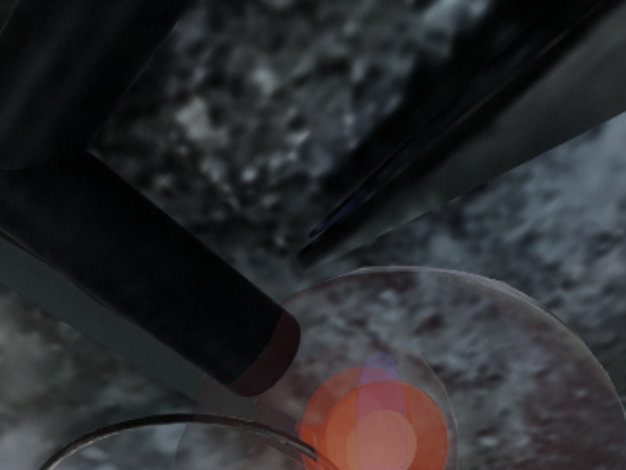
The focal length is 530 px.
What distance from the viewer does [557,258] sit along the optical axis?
0.09 meters

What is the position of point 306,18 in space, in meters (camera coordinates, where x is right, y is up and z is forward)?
(-0.002, 0.024, 0.066)

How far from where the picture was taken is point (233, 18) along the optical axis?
0.06 meters

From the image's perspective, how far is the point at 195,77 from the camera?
2.59 inches

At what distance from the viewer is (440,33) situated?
69mm

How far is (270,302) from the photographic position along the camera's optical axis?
7.2 cm

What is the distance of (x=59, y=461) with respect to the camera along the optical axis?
0.245 feet

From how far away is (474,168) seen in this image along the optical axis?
0.07m

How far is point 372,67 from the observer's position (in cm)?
6.9

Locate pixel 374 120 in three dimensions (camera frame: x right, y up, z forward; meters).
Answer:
(0.006, 0.014, 0.072)

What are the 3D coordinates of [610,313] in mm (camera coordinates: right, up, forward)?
(44, -13, 90)

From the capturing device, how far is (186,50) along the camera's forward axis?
64 millimetres

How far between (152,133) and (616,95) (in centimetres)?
5.2
